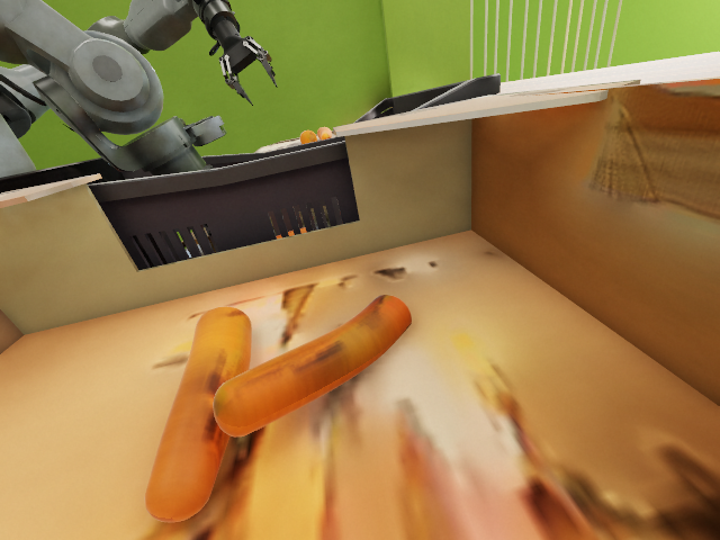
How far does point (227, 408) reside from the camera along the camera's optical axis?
0.431ft

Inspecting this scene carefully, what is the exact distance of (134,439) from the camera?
0.173 meters

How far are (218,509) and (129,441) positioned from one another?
7.9 centimetres

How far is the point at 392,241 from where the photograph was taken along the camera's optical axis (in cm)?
32.6

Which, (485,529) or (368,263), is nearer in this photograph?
(485,529)

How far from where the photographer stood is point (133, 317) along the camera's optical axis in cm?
29.6

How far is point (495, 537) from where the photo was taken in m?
0.110

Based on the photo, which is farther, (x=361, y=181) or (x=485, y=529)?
(x=361, y=181)

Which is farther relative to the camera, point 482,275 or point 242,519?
point 482,275

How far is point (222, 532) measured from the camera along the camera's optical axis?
126 millimetres

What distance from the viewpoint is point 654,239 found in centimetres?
14.6

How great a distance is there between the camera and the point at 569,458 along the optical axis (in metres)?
0.127

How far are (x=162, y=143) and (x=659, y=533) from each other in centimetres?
46.9

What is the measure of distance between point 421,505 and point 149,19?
1.051m

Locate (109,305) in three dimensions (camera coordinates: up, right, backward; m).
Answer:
(-0.035, -0.250, -0.305)

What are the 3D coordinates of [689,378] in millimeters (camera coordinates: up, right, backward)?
(-52, 157, -145)

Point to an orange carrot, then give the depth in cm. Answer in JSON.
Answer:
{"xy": [383, 318], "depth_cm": 19.9}

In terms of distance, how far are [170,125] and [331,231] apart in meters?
0.231
